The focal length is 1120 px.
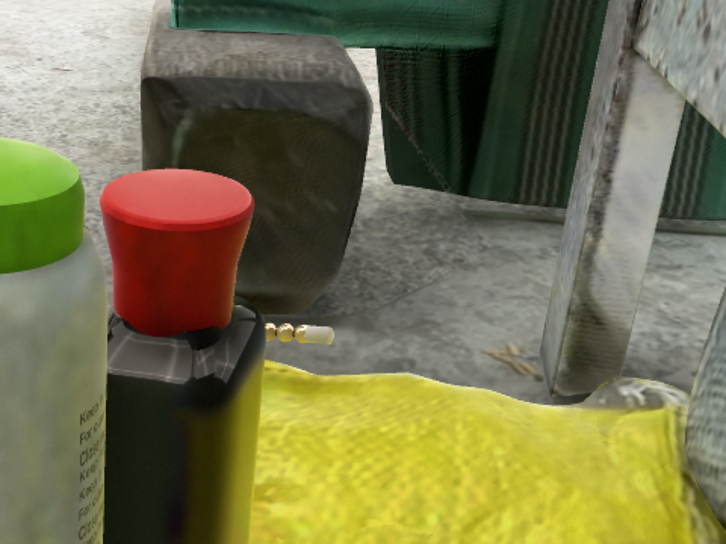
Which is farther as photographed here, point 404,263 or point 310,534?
point 404,263

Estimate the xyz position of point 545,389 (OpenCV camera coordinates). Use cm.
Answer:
(6.3, 4.0, 38.5)

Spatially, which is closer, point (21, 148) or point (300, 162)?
point (21, 148)

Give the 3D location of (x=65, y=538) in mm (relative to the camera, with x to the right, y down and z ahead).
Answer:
(-42, 38, 158)

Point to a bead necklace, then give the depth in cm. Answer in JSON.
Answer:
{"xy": [328, 334], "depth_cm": 32.3}

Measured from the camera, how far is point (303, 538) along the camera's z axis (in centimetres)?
27.7

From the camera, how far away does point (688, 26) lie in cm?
28.3

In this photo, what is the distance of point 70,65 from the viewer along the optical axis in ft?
2.229

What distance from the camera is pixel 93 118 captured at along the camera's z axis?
0.599m

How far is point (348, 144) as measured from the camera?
1.250 feet

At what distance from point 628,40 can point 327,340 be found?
0.411 ft

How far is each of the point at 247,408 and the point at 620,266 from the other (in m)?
0.188

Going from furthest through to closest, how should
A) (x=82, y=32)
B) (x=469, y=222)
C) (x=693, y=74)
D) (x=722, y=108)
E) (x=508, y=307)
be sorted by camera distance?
(x=82, y=32) → (x=469, y=222) → (x=508, y=307) → (x=693, y=74) → (x=722, y=108)

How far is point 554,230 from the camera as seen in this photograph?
0.523 meters

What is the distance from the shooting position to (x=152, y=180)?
0.206 metres

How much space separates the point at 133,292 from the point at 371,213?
12.66 inches

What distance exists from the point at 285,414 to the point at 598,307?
0.378 feet

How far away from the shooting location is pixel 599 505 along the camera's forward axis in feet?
0.943
